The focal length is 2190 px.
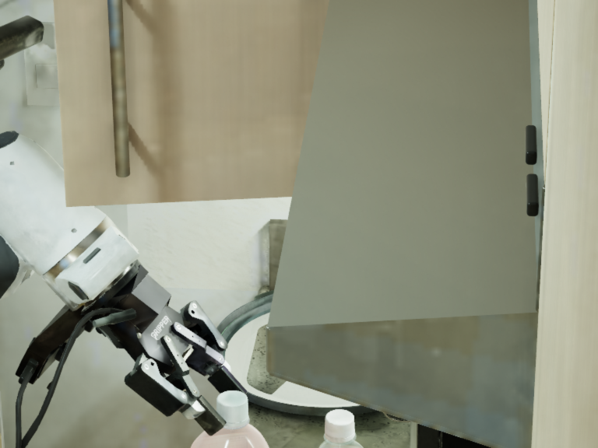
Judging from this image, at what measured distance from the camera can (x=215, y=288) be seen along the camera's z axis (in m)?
2.957

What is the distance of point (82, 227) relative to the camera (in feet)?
6.792

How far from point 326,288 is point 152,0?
65.6 centimetres

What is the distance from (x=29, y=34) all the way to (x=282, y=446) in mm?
586

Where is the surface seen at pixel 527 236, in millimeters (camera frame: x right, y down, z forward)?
(119, 7, 1142)

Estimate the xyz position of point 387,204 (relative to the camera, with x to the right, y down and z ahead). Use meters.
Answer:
(0.050, -0.011, 1.245)

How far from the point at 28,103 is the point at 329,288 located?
1715mm

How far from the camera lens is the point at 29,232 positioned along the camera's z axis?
2065 millimetres

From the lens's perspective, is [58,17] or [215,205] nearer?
[58,17]

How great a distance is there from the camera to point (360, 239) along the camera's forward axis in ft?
3.999

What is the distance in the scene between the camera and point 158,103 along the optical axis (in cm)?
183.1

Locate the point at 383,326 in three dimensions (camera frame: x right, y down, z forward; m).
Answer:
(0.043, 0.053, 1.125)

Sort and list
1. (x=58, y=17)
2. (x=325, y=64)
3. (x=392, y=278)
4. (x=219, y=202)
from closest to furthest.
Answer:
1. (x=392, y=278)
2. (x=325, y=64)
3. (x=58, y=17)
4. (x=219, y=202)

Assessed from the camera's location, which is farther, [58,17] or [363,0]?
[58,17]

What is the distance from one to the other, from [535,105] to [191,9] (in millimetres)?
627

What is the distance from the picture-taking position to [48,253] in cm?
206.9

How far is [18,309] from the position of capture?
118.07 inches

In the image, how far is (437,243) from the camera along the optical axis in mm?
1177

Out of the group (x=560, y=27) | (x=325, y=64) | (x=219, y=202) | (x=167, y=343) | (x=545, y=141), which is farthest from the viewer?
(x=219, y=202)

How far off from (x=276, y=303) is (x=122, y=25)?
61.6 centimetres

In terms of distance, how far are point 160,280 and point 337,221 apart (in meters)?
1.722

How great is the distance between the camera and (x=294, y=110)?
6.053 ft

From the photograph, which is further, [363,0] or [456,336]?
[363,0]
